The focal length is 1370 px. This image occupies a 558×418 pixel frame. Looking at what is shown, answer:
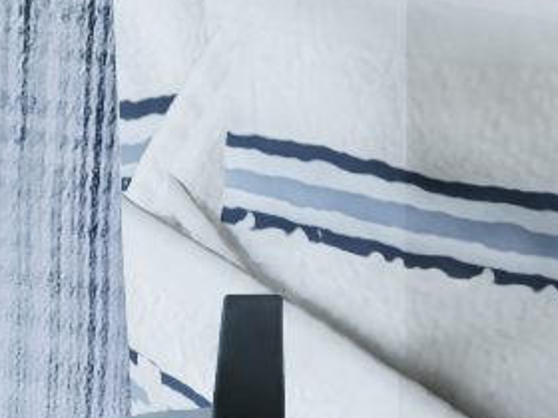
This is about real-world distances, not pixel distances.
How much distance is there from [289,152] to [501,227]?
39 millimetres

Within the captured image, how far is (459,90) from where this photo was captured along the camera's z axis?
8.82 inches

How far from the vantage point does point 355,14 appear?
0.227 m

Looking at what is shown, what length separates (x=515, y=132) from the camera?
223mm

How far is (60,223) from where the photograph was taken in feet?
0.876

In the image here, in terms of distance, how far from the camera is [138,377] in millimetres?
263

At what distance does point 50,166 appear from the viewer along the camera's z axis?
0.868 ft

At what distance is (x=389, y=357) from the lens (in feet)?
0.782

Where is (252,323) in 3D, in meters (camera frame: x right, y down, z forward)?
(-0.003, 0.013, 0.154)

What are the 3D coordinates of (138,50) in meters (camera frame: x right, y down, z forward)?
(-0.025, -0.028, 0.247)

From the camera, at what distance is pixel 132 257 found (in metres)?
0.256

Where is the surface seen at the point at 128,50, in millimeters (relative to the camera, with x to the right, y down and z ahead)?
(-27, -29, 248)

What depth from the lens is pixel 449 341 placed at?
0.769 ft
